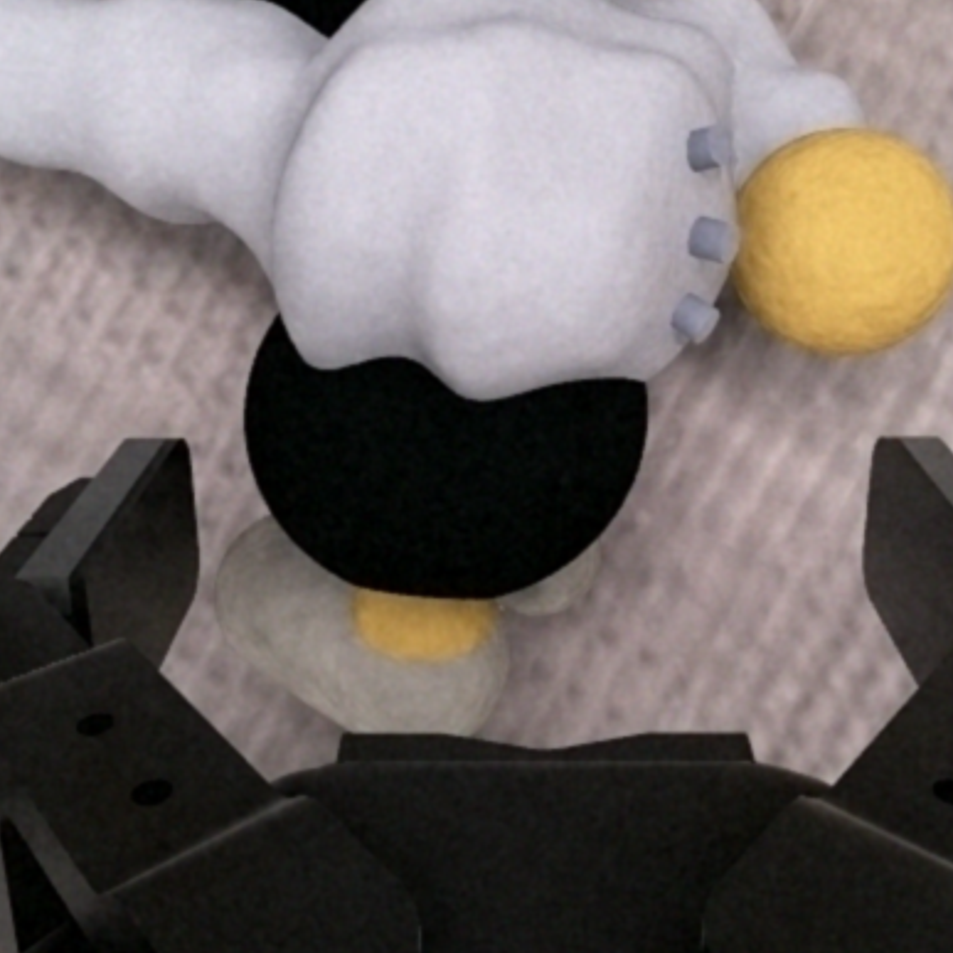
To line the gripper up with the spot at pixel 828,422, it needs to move 2.2 inches to the right.
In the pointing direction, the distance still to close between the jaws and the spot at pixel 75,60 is 0.9 inches.
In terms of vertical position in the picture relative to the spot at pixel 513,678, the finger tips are further up.
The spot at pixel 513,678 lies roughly 3.0 inches from the fingertips.
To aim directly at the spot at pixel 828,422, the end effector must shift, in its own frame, down.
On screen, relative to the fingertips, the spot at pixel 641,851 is lower.
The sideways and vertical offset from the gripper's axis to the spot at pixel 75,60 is 2.5 inches to the left and 2.1 inches up.
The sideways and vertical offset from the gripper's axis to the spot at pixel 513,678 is 0.1 inches to the left and 2.4 inches down.
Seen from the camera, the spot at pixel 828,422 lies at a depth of 8.7 inches.
